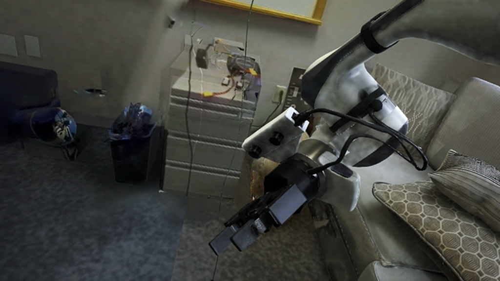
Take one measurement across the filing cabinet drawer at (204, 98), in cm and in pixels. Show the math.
True size ≈ 15.2 cm
Opposite edges: (202, 113), (208, 81)
Size in pixels = √((208 - 202)² + (113 - 81)²) = 33 px
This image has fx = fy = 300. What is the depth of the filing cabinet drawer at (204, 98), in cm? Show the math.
Depth = focal length · true size / size in pixels = 300 · 15.2 / 33 = 138.2 cm
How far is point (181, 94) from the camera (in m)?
1.307
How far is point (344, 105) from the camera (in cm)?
43.3
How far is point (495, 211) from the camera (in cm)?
82.0
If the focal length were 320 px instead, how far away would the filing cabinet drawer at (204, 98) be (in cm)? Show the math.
Depth = focal length · true size / size in pixels = 320 · 15.2 / 33 = 147.4 cm
